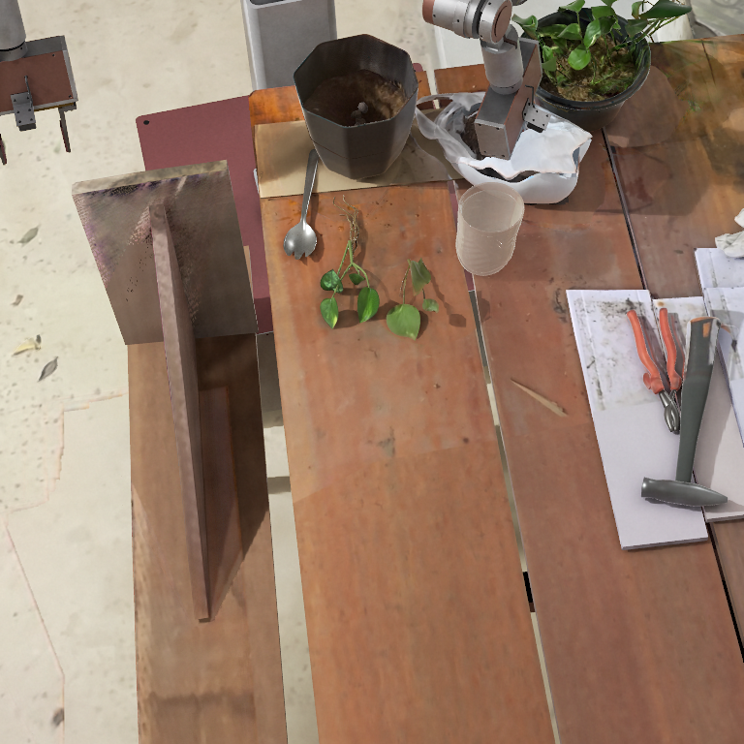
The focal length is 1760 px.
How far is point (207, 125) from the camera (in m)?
3.434
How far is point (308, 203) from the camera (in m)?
2.609
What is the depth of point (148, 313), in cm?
288.5
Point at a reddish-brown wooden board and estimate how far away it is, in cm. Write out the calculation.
Location: (184, 378)
Edge pixels: (164, 207), (209, 617)
Size in pixels = sqrt((209 - 164)**2 + (617 - 207)**2) = 412 px
Physical size ~ 62.7 cm
Depth = focal length * physical size / size in pixels = 1760 * 62.7 / 412 = 267.8 cm
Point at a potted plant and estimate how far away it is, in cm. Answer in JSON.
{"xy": [587, 76], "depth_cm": 266.3}
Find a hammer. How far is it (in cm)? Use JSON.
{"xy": [698, 374], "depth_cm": 238.1}
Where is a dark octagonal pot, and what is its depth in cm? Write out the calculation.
Location: (323, 85)
Edge pixels: (343, 37), (382, 174)
Size in pixels = sqrt((382 - 343)**2 + (174 - 37)**2) = 142 px
Physical size ~ 20.9 cm
Depth = focal length * physical size / size in pixels = 1760 * 20.9 / 142 = 259.0 cm
